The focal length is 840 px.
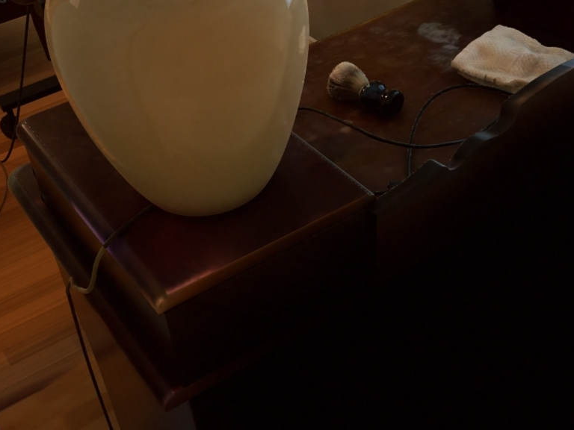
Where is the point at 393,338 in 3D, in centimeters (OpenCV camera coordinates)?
(12.6, 14.7, 99.3)

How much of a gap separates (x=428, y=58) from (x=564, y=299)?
40.3 centimetres

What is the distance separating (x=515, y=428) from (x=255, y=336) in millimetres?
699

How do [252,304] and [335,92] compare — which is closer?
[252,304]

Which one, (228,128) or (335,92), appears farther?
(335,92)

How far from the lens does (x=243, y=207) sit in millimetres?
819

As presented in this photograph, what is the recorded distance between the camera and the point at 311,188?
2.732 feet

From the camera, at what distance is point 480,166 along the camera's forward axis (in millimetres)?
884

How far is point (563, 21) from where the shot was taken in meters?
1.230

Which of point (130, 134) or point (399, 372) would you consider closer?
point (130, 134)

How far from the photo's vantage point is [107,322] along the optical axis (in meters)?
0.896

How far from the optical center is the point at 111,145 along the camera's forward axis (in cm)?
72.5

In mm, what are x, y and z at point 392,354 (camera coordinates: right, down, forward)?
(127, 169, 1011)

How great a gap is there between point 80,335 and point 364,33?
62.6 centimetres

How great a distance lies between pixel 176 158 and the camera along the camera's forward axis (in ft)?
2.339

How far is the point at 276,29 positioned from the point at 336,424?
1.759 ft

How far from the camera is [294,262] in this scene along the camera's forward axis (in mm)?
806
